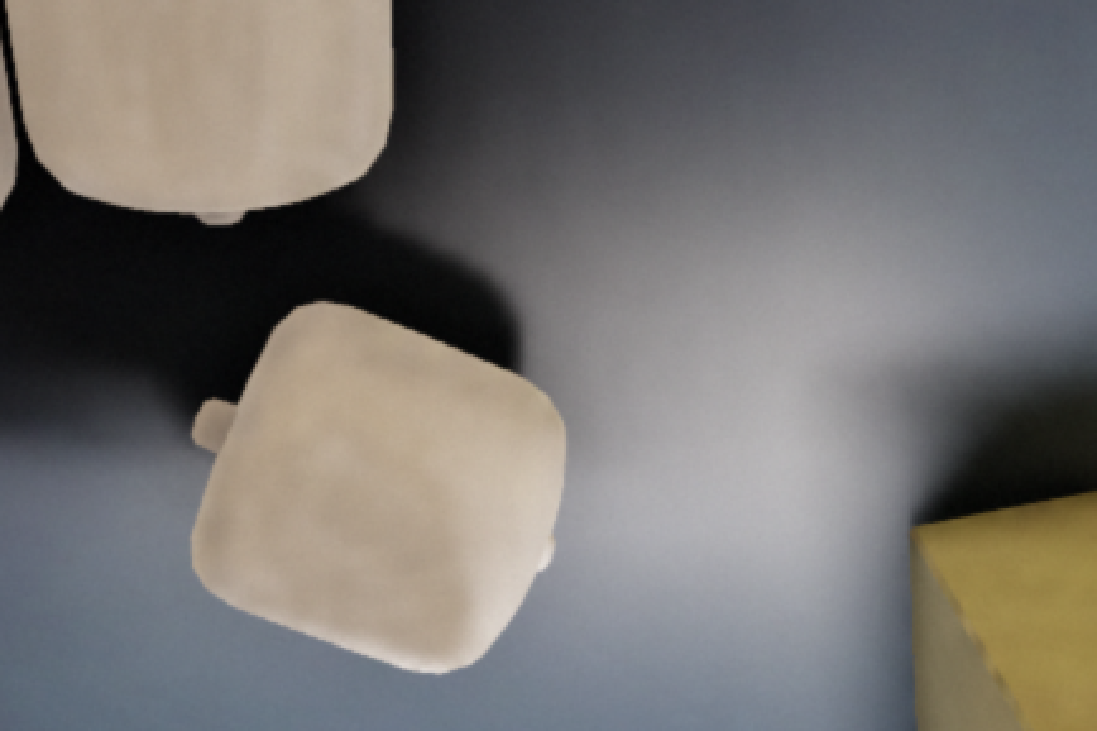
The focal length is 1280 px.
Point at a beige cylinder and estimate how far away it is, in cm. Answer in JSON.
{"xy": [438, 454], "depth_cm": 11.9}
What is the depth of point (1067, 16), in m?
0.131
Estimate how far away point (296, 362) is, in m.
0.119
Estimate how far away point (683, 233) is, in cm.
14.0
